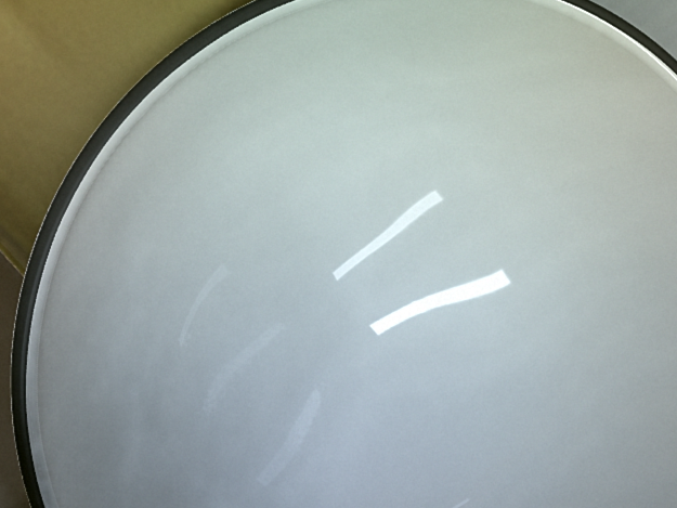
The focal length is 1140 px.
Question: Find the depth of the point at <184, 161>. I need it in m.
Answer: About 0.188 meters.

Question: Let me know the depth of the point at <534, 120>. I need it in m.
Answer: About 0.196 meters.

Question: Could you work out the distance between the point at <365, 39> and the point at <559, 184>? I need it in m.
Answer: About 0.047 meters.

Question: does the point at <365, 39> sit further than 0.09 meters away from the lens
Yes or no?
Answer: Yes.

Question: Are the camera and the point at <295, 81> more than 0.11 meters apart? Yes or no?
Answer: Yes.

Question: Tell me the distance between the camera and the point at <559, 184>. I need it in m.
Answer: About 0.203 meters.

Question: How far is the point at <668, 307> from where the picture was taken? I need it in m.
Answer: About 0.196 meters.

